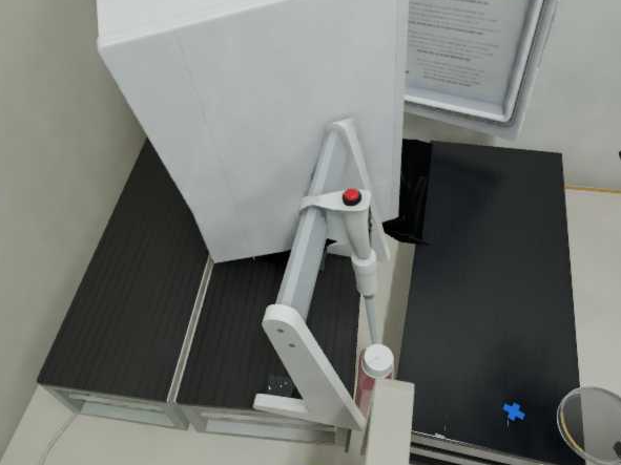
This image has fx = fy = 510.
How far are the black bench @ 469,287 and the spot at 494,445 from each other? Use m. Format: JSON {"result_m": 0.233}
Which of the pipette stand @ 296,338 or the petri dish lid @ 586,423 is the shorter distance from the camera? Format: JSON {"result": "pipette stand"}
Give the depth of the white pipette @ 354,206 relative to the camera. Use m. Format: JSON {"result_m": 0.510}
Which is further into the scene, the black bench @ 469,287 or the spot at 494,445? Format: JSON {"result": "black bench @ 469,287"}
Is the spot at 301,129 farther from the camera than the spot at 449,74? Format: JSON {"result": false}
